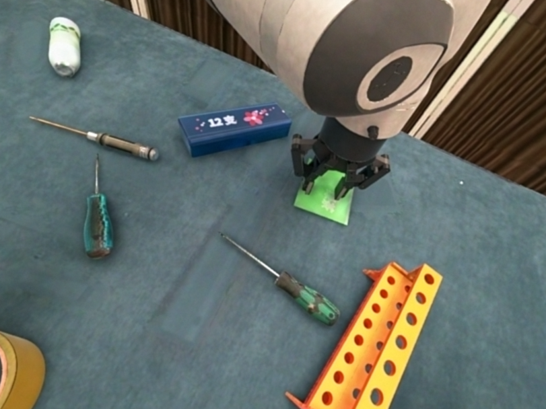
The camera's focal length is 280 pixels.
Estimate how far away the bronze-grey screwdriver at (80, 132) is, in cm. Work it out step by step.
True size ≈ 17.7 cm
Edges: (29, 117), (158, 155)
Apparent size = √((158 - 29)² + (155 - 117)²) = 134 px
Distance = focal length × true size / apparent size = 280 × 17.7 / 134 = 37.0 cm
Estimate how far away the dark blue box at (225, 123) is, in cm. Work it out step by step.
True size ≈ 16.1 cm
Edges: (183, 131), (286, 114)
Apparent size = √((286 - 183)² + (131 - 114)²) = 104 px
Distance = focal length × true size / apparent size = 280 × 16.1 / 104 = 43.3 cm
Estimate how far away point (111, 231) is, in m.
0.334
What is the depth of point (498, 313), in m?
0.417
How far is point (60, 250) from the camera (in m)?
0.321
